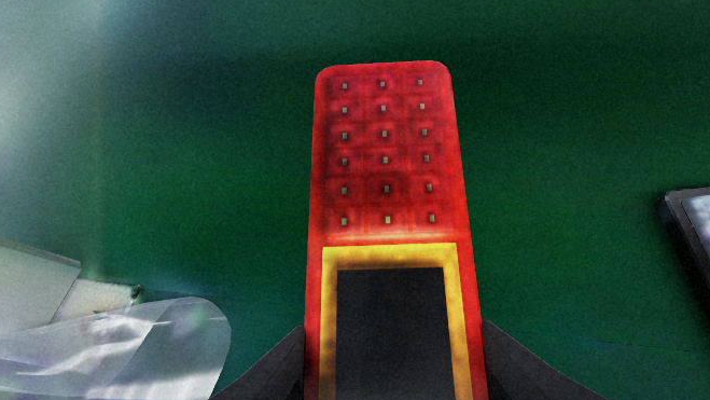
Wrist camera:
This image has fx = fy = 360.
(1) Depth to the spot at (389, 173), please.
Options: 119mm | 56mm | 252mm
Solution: 119mm
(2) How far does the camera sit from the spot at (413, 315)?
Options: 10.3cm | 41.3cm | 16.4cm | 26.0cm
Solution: 10.3cm
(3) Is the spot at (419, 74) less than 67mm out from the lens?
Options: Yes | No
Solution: No
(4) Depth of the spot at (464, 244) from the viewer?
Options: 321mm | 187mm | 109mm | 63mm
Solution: 109mm
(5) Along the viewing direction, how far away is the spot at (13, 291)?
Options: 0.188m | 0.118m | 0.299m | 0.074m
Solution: 0.188m
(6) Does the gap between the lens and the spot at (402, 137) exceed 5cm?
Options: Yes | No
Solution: Yes
